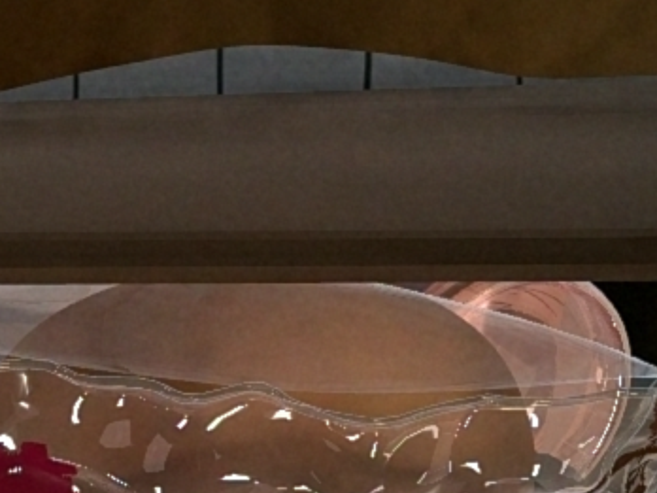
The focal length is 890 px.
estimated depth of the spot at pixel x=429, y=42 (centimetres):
17
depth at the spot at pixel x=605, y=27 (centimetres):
14
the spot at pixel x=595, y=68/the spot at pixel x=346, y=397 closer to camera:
spot at pixel x=346, y=397
